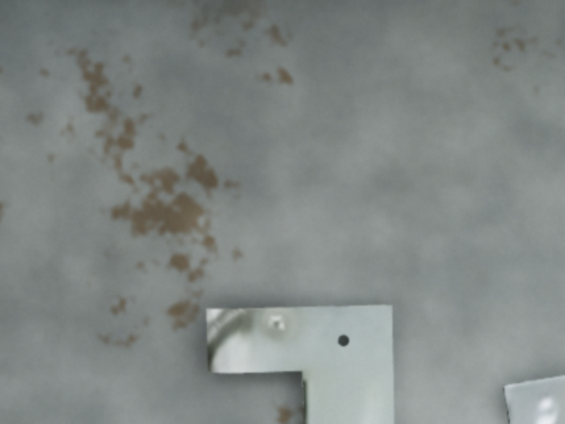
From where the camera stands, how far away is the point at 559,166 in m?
0.19

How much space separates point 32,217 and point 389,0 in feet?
0.38

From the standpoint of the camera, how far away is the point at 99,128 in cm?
19.4

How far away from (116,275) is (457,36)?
0.12 m

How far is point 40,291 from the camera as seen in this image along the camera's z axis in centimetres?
19.1

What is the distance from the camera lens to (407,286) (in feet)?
0.62

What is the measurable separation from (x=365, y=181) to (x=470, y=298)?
0.04 meters

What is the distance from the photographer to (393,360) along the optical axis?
18.9 centimetres

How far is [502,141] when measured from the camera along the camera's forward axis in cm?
19.3

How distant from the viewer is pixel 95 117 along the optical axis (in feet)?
0.64

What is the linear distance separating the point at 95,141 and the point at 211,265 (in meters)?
0.05

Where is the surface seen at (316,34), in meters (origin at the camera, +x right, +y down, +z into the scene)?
(0.010, -0.049, 0.195)

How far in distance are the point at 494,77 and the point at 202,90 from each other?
82mm

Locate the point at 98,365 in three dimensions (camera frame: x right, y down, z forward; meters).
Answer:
(-0.052, 0.043, 0.190)

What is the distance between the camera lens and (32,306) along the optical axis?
0.627ft

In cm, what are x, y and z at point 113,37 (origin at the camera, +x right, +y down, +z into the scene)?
(-4.7, -4.8, 19.6)

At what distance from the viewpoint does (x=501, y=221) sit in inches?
7.52
